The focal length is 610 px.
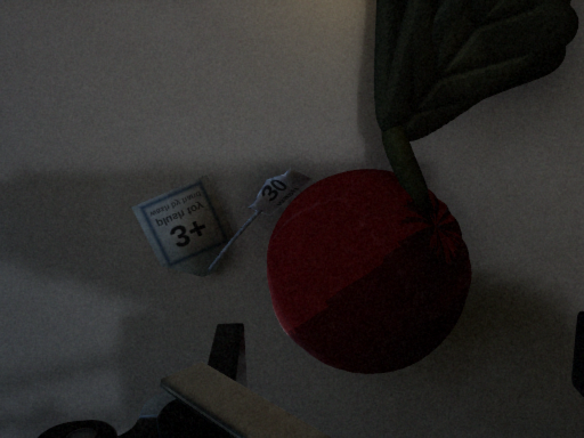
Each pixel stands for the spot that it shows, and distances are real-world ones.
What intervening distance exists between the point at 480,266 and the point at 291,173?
9.9cm

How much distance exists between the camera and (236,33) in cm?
24.5

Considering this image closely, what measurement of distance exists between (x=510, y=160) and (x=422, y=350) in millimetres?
98

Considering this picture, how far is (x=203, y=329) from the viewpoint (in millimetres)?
278

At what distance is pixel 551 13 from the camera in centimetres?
21.5

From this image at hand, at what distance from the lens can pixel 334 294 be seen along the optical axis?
199 mm

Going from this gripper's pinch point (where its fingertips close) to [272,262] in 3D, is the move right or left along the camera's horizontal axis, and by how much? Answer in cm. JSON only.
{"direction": "left", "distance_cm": 3.8}

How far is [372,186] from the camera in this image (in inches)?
8.54

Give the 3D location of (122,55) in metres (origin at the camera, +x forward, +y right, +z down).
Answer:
(0.247, -0.069, -0.067)

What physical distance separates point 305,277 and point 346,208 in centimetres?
2.8

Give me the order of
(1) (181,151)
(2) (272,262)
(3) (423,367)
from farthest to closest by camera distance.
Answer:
1. (3) (423,367)
2. (1) (181,151)
3. (2) (272,262)

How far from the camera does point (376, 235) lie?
0.664ft

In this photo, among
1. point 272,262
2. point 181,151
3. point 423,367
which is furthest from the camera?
point 423,367

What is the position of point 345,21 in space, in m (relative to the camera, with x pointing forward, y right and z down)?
(0.245, 0.021, -0.080)

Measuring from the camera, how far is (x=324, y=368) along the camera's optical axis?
0.284m

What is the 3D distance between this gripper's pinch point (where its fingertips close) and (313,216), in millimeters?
58

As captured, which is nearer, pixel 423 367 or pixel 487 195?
pixel 487 195

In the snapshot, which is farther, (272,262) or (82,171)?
(82,171)

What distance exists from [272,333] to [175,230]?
65mm

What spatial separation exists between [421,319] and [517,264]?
0.299 feet

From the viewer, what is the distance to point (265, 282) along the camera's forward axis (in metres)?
0.273

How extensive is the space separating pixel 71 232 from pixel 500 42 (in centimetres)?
19.0

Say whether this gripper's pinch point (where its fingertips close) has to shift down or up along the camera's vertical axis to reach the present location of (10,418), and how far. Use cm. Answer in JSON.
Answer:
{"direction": "down", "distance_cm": 6.3}

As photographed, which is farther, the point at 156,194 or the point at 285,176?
the point at 156,194

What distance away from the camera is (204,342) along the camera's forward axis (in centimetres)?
28.0

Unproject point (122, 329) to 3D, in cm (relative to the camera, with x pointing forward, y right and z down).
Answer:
(27.7, -7.7, 5.0)

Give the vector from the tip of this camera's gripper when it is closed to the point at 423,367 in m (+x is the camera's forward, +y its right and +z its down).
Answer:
(0.115, 0.031, 0.039)
